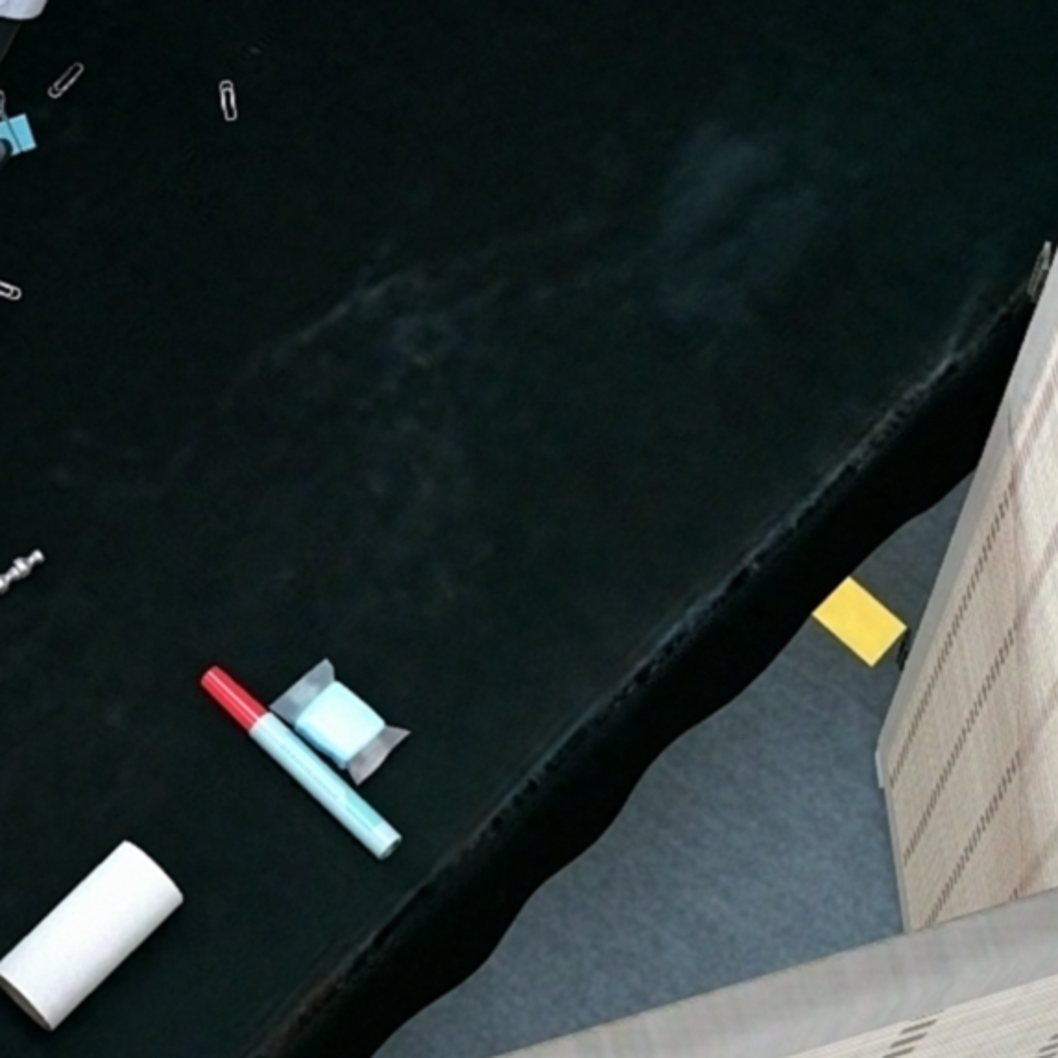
Prompt: What would you say the width of the white roll is?
Response: Roughly 0.05 m.

Prompt: How big is the white roll along its longest side?
Response: Roughly 0.11 m.

